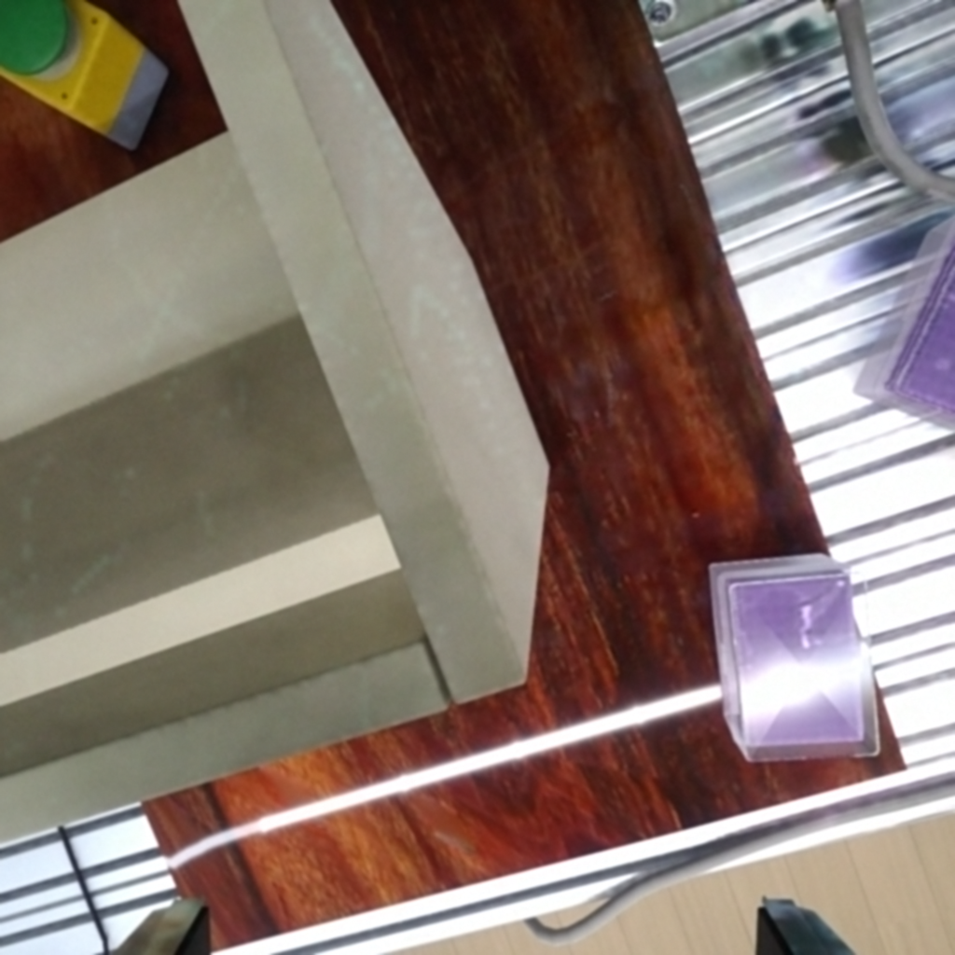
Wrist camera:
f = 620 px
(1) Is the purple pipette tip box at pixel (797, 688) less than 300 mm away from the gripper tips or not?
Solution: No.
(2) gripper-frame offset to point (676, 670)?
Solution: 152 mm right, 99 mm down and 345 mm forward.
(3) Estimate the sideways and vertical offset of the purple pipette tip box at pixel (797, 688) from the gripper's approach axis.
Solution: 209 mm right and 84 mm down.
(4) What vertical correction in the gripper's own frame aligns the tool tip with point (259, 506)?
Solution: 59 mm up.
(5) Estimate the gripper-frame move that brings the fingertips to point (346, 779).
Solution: 111 mm left, 207 mm down and 380 mm forward.
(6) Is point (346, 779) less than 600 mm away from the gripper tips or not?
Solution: Yes.
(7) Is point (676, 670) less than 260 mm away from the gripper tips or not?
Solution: No.
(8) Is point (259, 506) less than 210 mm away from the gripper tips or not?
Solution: Yes.
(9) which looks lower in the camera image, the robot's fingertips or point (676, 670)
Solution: The robot's fingertips.
